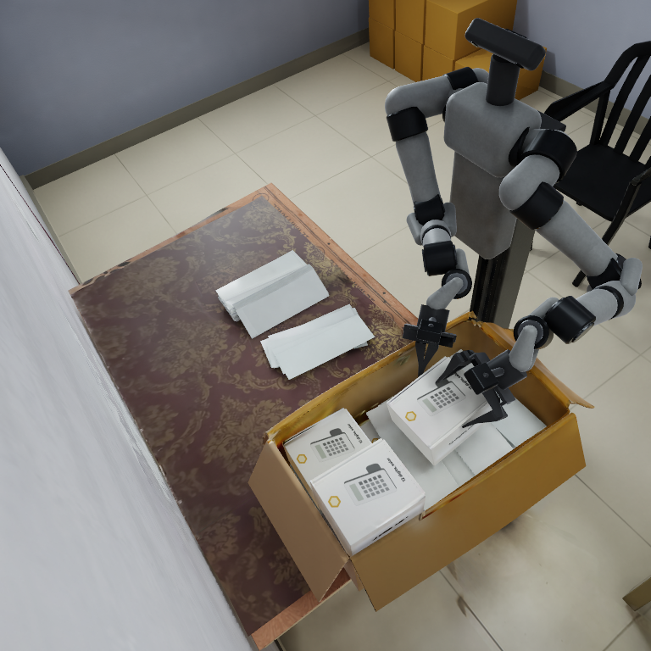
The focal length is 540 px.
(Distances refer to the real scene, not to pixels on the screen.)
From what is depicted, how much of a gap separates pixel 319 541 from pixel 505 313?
3.690 ft

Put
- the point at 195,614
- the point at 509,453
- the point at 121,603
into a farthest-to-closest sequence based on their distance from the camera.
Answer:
the point at 509,453, the point at 195,614, the point at 121,603

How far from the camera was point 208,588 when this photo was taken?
3.144ft

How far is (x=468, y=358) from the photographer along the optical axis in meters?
0.99

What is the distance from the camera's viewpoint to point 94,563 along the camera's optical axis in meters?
0.43

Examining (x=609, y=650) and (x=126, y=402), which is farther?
(x=609, y=650)

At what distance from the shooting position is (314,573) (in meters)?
0.96

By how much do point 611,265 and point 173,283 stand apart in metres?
1.18

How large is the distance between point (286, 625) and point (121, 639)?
76.1 centimetres

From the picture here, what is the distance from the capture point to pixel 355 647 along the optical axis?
173.7 centimetres

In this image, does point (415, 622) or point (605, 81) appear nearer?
point (415, 622)

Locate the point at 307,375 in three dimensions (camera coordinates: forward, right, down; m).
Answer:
(1.403, -0.047, 0.130)

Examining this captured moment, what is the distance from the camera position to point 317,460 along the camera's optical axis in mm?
1056

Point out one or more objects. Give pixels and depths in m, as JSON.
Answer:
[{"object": "white insert", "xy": [292, 364], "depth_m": 1.408}, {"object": "big orange cardboard box", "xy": [541, 475], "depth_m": 1.014}, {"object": "black chair", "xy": [618, 175], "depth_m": 2.354}, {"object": "white folded sheet", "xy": [269, 274], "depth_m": 1.587}]

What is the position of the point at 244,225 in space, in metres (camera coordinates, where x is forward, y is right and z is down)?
(1.783, -0.265, -0.329)

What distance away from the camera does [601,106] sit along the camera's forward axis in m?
2.39

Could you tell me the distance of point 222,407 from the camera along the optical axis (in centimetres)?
137.0

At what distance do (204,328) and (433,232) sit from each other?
2.335 ft
